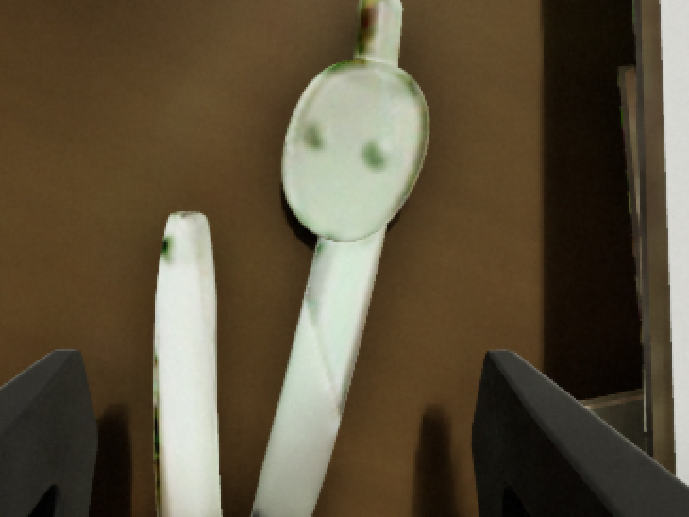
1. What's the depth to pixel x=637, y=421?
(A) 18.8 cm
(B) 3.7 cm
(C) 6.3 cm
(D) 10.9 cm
D
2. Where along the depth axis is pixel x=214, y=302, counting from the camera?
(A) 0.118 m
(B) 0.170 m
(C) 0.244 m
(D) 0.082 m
A
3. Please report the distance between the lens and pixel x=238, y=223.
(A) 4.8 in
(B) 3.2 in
A
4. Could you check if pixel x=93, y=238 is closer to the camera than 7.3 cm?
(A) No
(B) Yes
A
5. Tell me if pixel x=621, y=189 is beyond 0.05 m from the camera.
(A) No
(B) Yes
B
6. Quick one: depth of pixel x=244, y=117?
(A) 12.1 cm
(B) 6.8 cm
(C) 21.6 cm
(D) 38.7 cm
A
